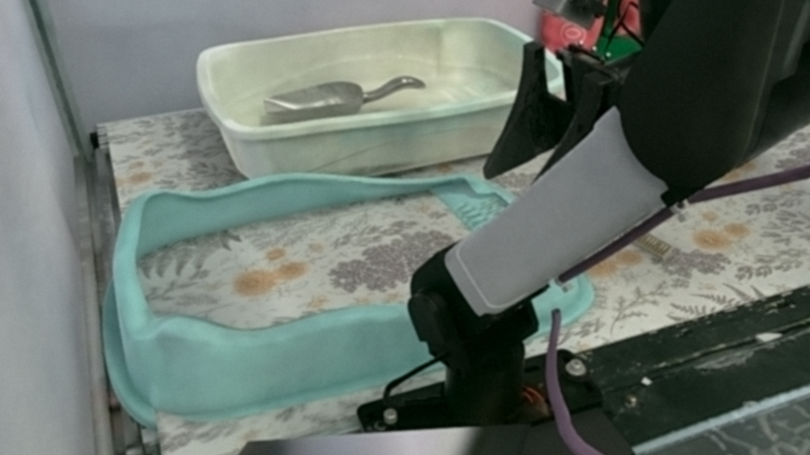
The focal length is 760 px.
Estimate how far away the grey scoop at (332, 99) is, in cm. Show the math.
Physical size ≈ 23.5 cm
Edges: (265, 108), (426, 88)
Size in the image = √((426 − 265)² + (108 − 88)²) = 162 px
Depth = focal length × physical size / size in the image = 760 × 23.5 / 162 = 110.2 cm
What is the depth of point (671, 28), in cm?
31.1
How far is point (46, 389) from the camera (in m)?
0.544
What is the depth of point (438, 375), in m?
0.686
